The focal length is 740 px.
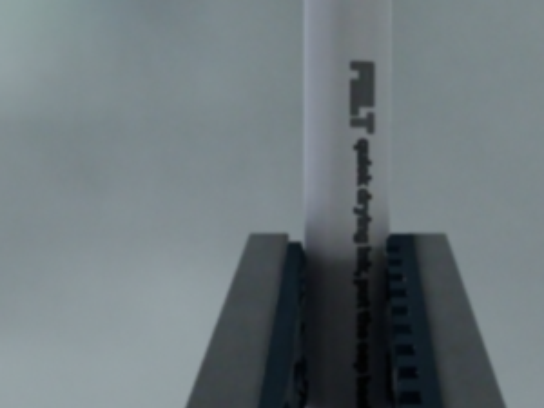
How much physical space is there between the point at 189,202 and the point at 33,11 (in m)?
0.066

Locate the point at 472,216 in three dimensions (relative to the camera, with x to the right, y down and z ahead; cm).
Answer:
(5.5, 0.4, 19.7)

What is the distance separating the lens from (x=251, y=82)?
0.194 meters

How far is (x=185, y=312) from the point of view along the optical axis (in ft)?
0.782

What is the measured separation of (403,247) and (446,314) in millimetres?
18

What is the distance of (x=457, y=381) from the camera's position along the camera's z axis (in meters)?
0.075

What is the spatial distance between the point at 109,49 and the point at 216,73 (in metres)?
0.030

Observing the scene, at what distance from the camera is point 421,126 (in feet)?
0.616

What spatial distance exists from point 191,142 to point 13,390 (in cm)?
12.6

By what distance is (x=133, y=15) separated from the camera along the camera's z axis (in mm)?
194

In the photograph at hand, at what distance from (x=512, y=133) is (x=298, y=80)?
57 millimetres

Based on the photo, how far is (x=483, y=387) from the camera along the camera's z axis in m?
0.074

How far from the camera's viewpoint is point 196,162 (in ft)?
0.690

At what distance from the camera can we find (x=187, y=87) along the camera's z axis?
0.200m

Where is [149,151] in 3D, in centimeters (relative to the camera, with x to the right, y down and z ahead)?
(-3.4, -1.5, 21.3)

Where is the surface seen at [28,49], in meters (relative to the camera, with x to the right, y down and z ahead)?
(-0.066, -0.042, 0.207)

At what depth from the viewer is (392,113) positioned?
18.8cm
